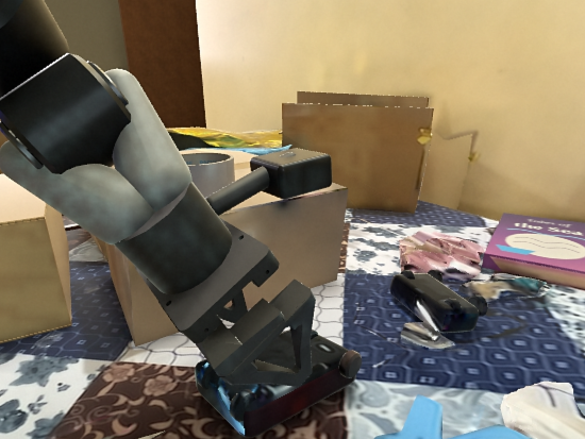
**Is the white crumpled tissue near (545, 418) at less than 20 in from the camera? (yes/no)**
Yes.

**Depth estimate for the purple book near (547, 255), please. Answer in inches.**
21 in.

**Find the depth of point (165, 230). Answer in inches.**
8 in.

